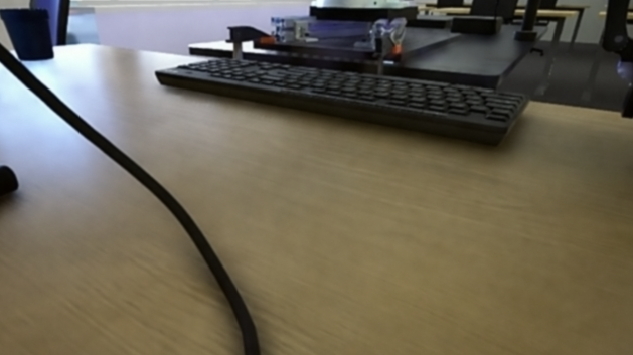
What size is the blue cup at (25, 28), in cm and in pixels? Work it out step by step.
Physical span ≈ 8.7 cm
Opposite edges: (23, 8), (29, 61)
Apparent span = √((29 - 23)² + (61 - 8)²) = 53 px
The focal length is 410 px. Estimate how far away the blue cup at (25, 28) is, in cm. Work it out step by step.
Depth = focal length × physical span / apparent span = 410 × 8.7 / 53 = 67.3 cm
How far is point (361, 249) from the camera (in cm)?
20.1
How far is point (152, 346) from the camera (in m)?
0.14
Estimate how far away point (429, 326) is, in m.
0.15
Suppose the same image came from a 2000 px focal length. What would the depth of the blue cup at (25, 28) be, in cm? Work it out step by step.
Depth = focal length × physical span / apparent span = 2000 × 8.7 / 53 = 328.3 cm
